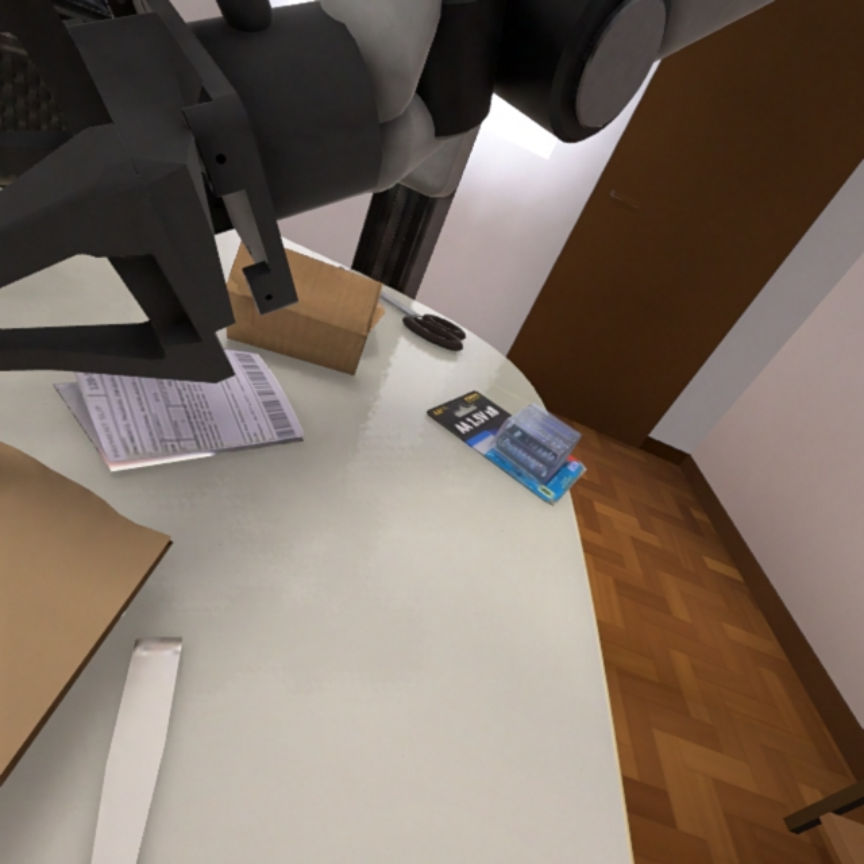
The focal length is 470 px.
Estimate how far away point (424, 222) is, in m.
0.727
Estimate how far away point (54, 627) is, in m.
0.126
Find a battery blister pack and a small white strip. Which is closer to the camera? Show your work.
Battery blister pack: at (533, 432), depth ≈ 36.0 cm
Small white strip: at (126, 767), depth ≈ 14.2 cm
Depths: 14.2 < 36.0
Answer: small white strip
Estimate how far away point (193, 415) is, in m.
0.260
